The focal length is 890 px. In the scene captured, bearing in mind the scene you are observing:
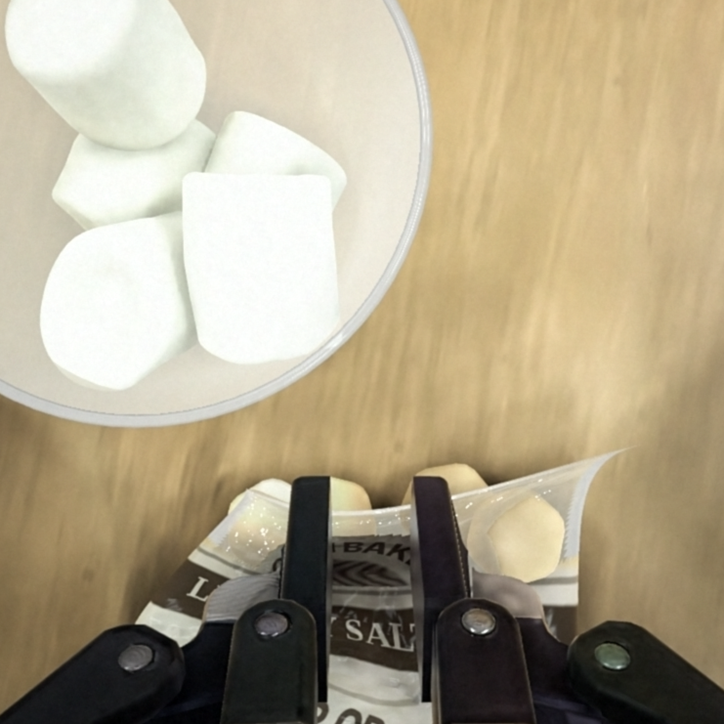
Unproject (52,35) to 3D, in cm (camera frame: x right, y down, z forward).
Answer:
(-5.3, -5.6, 15.1)

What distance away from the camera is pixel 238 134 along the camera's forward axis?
0.18m

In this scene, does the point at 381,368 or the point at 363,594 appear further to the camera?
the point at 381,368

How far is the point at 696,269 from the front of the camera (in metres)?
0.20

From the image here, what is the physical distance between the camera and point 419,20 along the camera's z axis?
20.8 cm

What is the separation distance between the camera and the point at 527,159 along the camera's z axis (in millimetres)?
205

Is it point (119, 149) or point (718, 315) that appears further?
point (718, 315)

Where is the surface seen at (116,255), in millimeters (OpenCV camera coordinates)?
(-45, -19, 161)

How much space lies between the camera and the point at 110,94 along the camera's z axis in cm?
15.7

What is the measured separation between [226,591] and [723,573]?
118 mm

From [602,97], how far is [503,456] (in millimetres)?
86

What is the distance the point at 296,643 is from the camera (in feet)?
0.41

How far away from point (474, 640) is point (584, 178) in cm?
12.0

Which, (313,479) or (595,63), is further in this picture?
(595,63)

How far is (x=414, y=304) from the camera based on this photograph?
20.3cm

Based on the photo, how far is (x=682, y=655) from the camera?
197mm

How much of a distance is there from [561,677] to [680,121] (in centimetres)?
13.6
